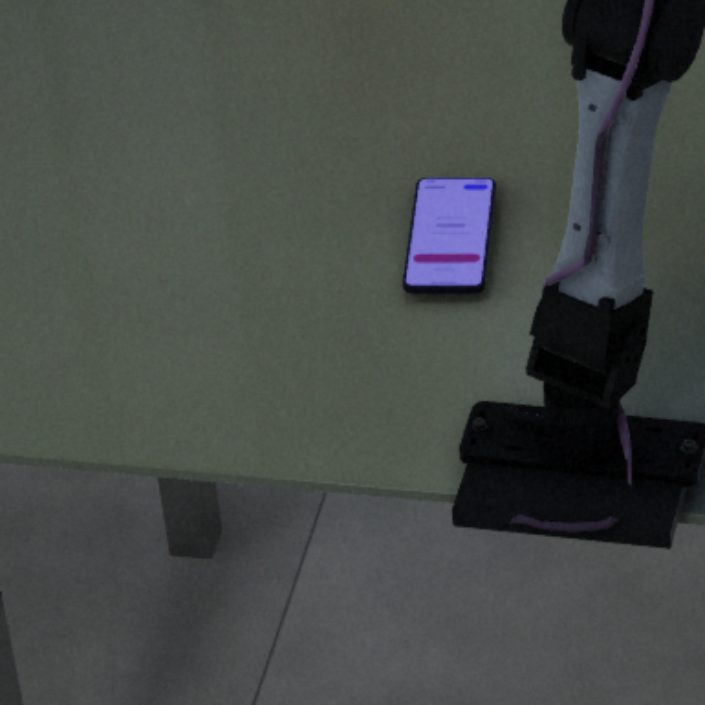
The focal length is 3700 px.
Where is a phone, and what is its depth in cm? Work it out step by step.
Position in the image: (449, 262)
Edge pixels: (410, 231), (490, 240)
Size in the image = sqrt((490 - 410)**2 + (240 - 231)**2) = 81 px
Physical size ~ 7.4 cm
Distance from the camera = focal length * physical size / size in the image = 3700 * 7.4 / 81 = 338.0 cm
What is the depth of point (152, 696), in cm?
395.1
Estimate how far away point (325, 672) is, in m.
3.968
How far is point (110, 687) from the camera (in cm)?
396.4
